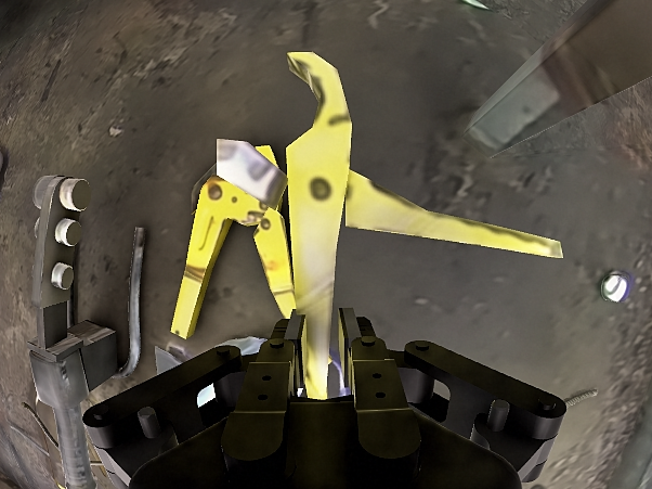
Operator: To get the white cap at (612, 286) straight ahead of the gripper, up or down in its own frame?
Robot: You'd move down.
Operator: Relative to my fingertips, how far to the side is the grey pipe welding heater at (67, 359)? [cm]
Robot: From here, 23.9cm left.
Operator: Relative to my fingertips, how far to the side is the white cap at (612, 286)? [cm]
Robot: From here, 36.5cm right.
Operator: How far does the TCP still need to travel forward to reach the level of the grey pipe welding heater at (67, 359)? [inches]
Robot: Roughly 2.9in.
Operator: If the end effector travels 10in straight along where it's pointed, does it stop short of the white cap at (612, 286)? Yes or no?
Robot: No.
